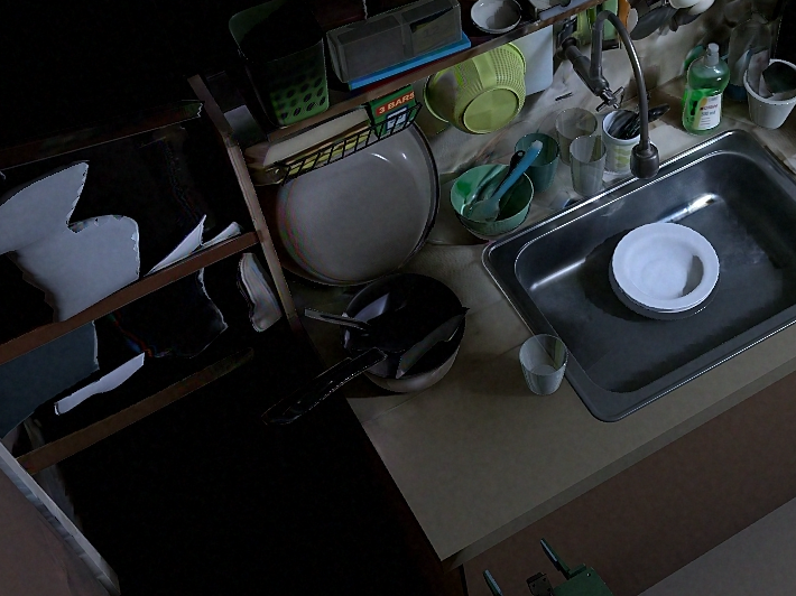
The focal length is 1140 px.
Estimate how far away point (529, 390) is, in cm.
196.8
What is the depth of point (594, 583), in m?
1.511
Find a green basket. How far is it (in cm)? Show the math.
Pixel: (275, 82)
Opposite edges: (263, 2), (312, 117)
Apparent span = √((312 − 263)² + (117 − 2)²) = 125 px
Real span ≈ 16.9 cm
Distance from the camera = focal length × real span ÷ apparent span = 1140 × 16.9 ÷ 125 = 154.1 cm
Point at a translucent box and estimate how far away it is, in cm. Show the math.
Pixel: (375, 43)
Opposite edges: (331, 63), (460, 19)
Apparent span = √((460 − 331)² + (63 − 19)²) = 136 px
Real span ≈ 20.0 cm
Distance from the camera = focal length × real span ÷ apparent span = 1140 × 20.0 ÷ 136 = 167.6 cm
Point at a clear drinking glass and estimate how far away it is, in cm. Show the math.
Pixel: (544, 378)
Opposite edges: (543, 333), (543, 395)
Apparent span = 395 − 333 = 62 px
Real span ≈ 10.8 cm
Distance from the camera = focal length × real span ÷ apparent span = 1140 × 10.8 ÷ 62 = 198.6 cm
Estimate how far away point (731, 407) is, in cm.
201.0
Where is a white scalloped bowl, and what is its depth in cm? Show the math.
Pixel: (685, 278)
Opposite edges: (612, 266), (718, 266)
Apparent span = 718 − 612 = 106 px
Real span ≈ 20.4 cm
Distance from the camera = focal length × real span ÷ apparent span = 1140 × 20.4 ÷ 106 = 219.4 cm
